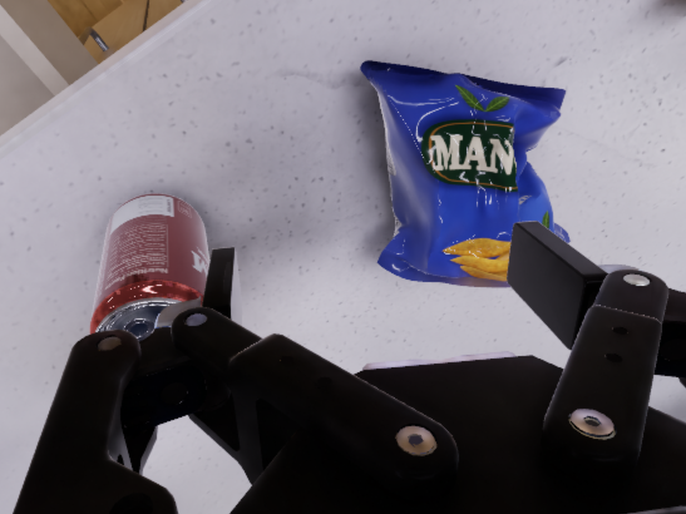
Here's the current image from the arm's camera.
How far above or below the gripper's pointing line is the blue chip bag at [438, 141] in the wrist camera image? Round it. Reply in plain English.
About 1 cm up.
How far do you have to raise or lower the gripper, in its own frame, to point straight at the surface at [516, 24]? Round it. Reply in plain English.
Estimate: 6 cm up.
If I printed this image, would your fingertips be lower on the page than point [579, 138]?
Yes.
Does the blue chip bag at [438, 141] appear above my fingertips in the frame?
Yes.
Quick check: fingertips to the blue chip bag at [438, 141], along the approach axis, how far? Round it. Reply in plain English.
10 cm forward.
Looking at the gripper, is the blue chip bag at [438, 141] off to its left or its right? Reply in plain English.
My answer: right.
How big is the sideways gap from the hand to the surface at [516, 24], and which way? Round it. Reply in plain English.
11 cm right, more or less.
